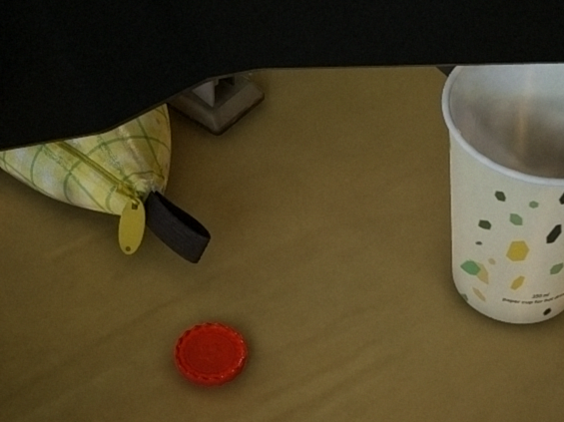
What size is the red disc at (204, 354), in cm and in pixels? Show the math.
Actual span: about 3.2 cm
Edges: (174, 354), (246, 354)
Span in the image = 246 - 174 = 72 px
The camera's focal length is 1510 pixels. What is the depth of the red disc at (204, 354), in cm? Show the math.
Depth = focal length * actual span / span in the image = 1510 * 3.2 / 72 = 67.1 cm
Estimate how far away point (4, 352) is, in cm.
67.2
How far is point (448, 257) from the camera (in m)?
0.721
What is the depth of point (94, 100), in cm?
28.4
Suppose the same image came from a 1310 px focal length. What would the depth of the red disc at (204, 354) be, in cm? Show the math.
Depth = focal length * actual span / span in the image = 1310 * 3.2 / 72 = 58.2 cm
